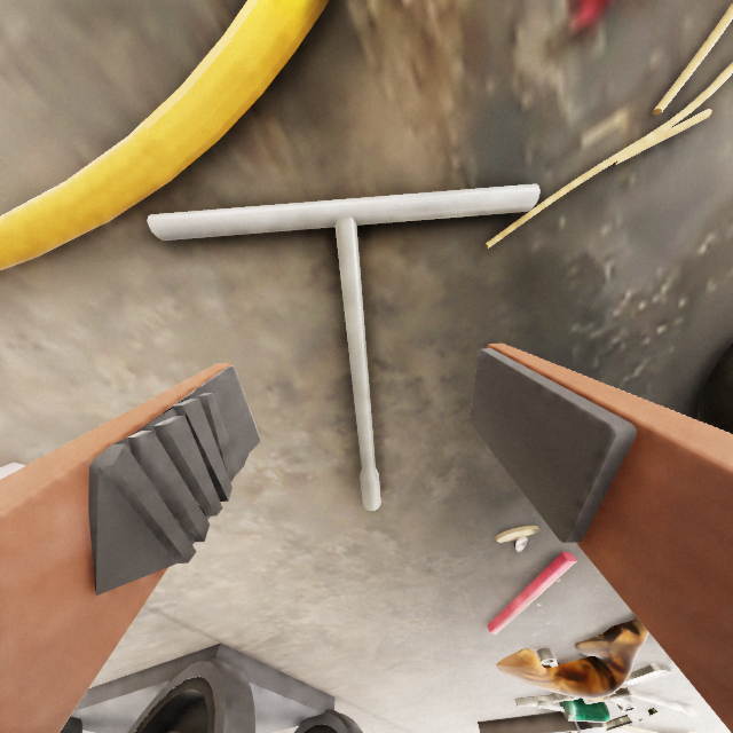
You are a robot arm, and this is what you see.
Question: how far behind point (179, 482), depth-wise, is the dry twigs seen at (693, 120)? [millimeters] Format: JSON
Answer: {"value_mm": 55}

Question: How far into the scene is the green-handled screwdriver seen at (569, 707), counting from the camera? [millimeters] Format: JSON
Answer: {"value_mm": 393}

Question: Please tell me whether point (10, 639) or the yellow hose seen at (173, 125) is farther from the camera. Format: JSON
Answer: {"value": "yellow hose seen at (173, 125)"}

